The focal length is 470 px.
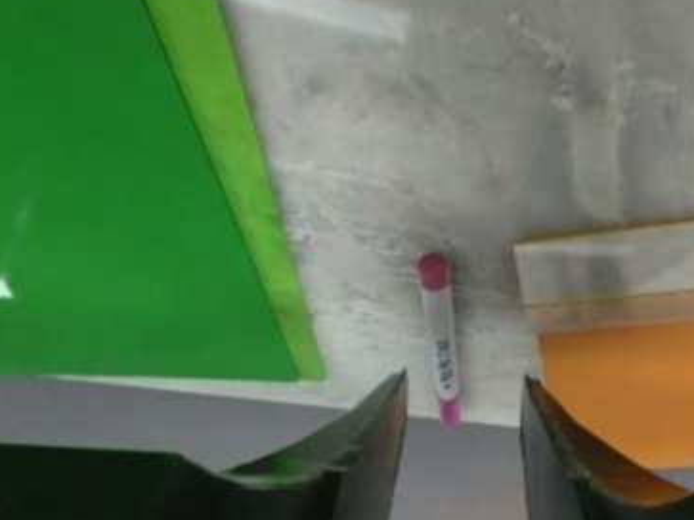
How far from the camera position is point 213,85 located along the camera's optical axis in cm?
11.0

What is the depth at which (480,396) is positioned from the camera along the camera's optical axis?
22.0cm

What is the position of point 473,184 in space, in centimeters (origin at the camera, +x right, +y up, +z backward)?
(3.5, 1.9, -11.7)

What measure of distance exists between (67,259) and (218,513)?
0.445 feet

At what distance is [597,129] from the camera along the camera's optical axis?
0.096 meters

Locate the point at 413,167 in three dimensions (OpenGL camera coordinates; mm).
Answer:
(20, 22, -117)

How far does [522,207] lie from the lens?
119 mm

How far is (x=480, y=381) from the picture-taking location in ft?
0.676

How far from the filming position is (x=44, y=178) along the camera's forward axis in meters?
0.141

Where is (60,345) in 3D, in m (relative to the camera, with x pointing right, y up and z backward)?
(-0.100, -0.035, -0.218)

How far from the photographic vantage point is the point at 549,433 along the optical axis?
93 millimetres

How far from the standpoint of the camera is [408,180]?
0.121 m

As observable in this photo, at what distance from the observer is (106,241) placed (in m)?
0.158
